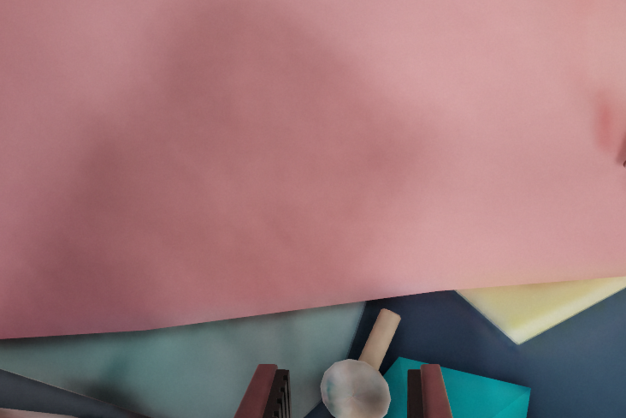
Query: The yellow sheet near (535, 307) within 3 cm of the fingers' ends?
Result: No.
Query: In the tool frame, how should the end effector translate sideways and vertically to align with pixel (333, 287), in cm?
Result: 0.6 cm to the left, 1.6 cm up.
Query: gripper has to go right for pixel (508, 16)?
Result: Yes.
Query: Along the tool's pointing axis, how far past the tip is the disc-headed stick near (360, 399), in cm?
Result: 0.6 cm.
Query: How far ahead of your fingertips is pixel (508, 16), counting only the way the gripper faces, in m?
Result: 0.069 m.
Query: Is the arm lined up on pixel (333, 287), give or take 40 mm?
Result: Yes.
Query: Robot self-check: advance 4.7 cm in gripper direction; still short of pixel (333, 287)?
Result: No.
